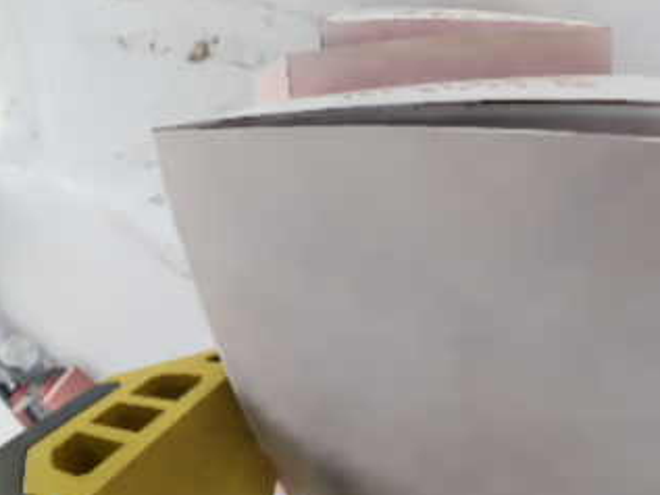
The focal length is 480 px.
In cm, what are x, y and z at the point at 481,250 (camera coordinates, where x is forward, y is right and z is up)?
(3.3, 1.1, 0.0)

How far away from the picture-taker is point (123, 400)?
0.251 ft

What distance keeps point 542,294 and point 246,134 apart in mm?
32

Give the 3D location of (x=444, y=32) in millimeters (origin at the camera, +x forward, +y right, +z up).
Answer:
(108, 26, 53)

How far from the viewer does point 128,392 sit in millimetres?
80

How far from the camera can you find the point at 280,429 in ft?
0.237

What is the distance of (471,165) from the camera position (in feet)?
0.103

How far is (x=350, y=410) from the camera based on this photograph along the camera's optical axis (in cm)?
5.5

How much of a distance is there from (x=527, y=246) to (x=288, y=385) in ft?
0.136

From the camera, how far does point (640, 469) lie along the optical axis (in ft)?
0.100

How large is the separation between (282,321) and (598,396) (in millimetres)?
36

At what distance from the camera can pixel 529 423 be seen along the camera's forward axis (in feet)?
0.121

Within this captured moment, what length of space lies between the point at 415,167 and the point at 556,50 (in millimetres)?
89

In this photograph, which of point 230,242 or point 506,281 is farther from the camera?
point 230,242

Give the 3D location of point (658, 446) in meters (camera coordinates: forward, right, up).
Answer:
(0.029, 0.024, -0.016)

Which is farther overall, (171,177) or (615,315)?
(171,177)

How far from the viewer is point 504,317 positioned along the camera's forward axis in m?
0.034

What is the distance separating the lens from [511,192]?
1.18 inches

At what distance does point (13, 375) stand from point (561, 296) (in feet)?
1.504

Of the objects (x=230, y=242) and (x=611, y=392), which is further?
(x=230, y=242)

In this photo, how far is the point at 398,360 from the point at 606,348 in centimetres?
2.0
